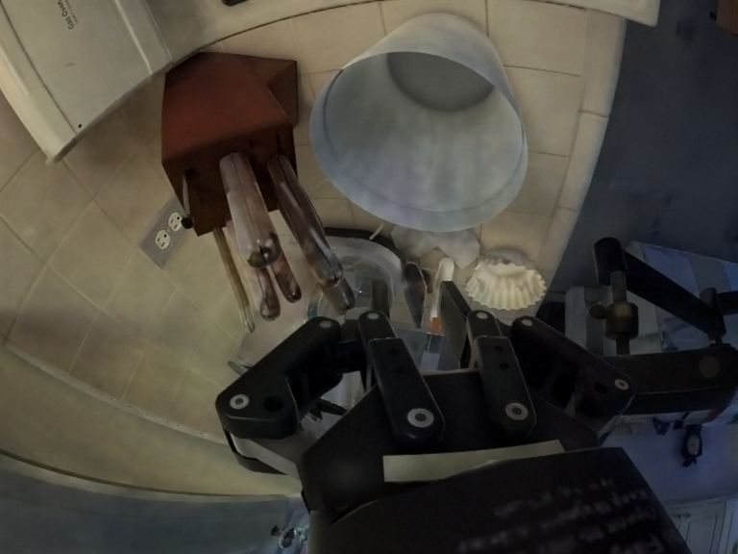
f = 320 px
depth at the translucent plastic container @ (x=378, y=142): 281 mm
3D distance between the fluted container @ (x=517, y=268) and the translucent plastic container @ (x=378, y=142): 390 mm
camera range to the fluted container @ (x=517, y=268): 548 mm
the utensil @ (x=247, y=312) camera distance: 260 mm
the spot at pixel (x=695, y=408) depth from viewpoint: 113 mm
